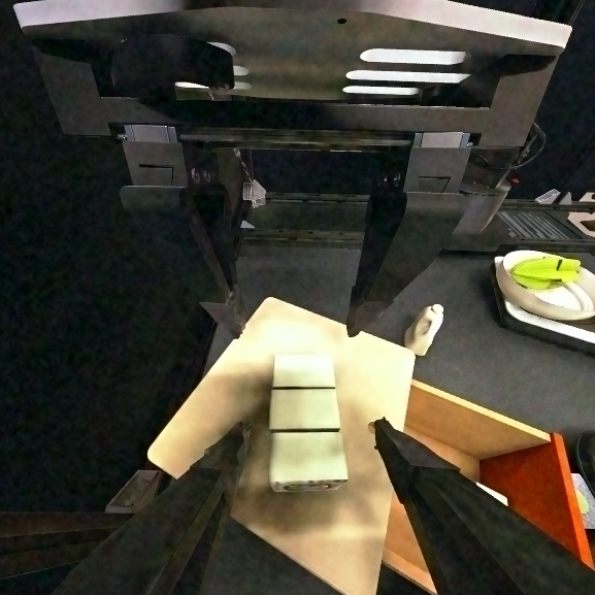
Please compare the white rectangular block near x=324, y=414 and the toy detergent jug near x=417, y=338 and say which is nearer to the camera.
[a] the toy detergent jug [b] the white rectangular block
[b] the white rectangular block
Which has the larger depth value, point x=110, y=253 or point x=467, y=46?
[a] point x=467, y=46 [b] point x=110, y=253
[b] point x=110, y=253
What's the distance to point x=268, y=502 from the camera position?
[a] 8.9 cm [b] 12.5 cm
[b] 12.5 cm
From this vantage point, how far off is point x=591, y=452?
[a] 21.2 cm [b] 14.5 cm
[a] 21.2 cm
Estimate the camera's range to point x=409, y=532.
[a] 60.1 cm [b] 33.2 cm [c] 18.4 cm
[c] 18.4 cm
